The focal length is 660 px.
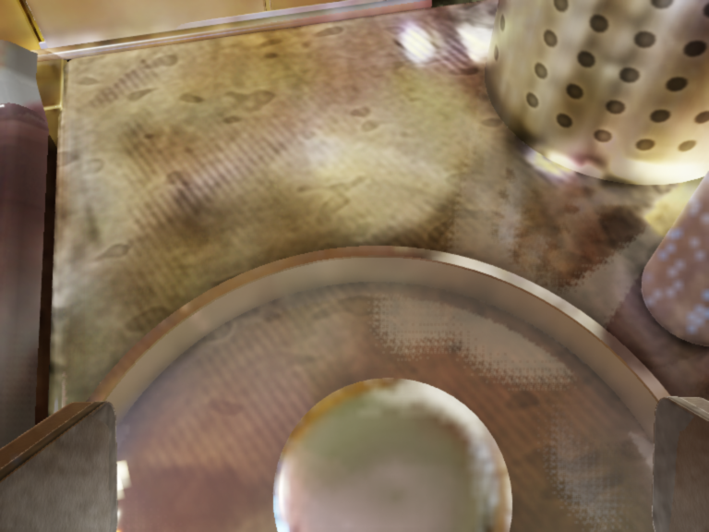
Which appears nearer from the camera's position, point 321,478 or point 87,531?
point 87,531

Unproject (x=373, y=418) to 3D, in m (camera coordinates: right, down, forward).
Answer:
(0.004, 0.031, 0.131)

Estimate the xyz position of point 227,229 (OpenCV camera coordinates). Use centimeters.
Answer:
(-4.6, -1.3, 23.6)

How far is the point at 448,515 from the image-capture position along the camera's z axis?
0.396ft

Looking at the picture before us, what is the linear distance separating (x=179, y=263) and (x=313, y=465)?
12.1 cm

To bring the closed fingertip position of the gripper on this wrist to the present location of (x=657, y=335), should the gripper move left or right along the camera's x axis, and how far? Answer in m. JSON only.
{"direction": "right", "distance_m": 0.093}

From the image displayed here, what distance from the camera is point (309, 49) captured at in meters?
0.291

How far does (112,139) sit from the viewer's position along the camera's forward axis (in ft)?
0.855

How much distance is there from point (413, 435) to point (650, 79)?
14.7 cm

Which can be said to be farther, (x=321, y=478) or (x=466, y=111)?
(x=466, y=111)

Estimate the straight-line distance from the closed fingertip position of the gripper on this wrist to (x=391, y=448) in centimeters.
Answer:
2.2

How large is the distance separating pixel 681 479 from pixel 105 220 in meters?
0.206

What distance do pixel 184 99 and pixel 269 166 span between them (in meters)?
0.054

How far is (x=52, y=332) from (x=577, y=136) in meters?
0.195

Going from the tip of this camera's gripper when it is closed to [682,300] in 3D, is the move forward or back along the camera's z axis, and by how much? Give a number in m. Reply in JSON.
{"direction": "forward", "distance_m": 0.092}

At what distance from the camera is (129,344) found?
0.210 m

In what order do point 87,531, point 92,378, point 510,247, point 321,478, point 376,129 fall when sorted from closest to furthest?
point 87,531
point 321,478
point 92,378
point 510,247
point 376,129

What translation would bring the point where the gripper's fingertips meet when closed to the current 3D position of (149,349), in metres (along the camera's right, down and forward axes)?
(-0.066, -0.004, 0.089)

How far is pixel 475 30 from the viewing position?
29.8 cm

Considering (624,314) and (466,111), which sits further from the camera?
(466,111)

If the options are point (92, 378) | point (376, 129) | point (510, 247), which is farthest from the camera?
point (376, 129)

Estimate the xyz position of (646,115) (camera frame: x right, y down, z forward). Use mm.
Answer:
(98, -50, 220)

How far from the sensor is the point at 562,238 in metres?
0.233

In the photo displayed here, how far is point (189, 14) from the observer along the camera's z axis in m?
0.289

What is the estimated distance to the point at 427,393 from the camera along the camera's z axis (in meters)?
0.135

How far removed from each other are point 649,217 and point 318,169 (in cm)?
12.4

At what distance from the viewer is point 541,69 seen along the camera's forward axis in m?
0.231
